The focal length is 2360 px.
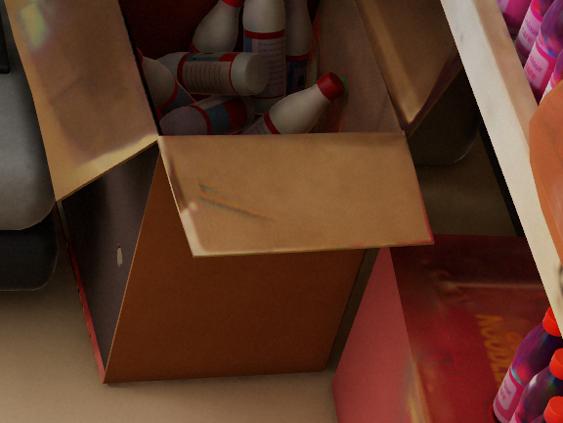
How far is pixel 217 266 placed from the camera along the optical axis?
7.001 feet

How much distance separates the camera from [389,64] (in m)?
2.13

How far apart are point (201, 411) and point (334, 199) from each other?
1.024ft

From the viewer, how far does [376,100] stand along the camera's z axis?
2139 mm

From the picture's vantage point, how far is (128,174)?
83.08 inches

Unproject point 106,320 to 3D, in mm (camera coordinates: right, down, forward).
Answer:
(-164, 102, 2212)

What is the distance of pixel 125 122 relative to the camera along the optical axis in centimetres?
202.7

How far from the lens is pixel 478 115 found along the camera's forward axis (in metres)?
2.50

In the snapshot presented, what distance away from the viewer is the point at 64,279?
2301 millimetres

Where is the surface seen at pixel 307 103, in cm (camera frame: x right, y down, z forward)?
(2.4, -10.1, 221.1)

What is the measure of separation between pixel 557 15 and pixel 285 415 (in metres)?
0.58

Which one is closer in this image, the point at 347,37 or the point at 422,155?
the point at 347,37

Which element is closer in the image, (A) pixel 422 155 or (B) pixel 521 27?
(B) pixel 521 27

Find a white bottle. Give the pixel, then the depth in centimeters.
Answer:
(192, 70), 222.6 centimeters

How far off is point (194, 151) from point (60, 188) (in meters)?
0.12

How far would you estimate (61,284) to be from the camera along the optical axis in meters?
2.30

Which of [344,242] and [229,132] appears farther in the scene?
[229,132]

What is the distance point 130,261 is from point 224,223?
0.17m
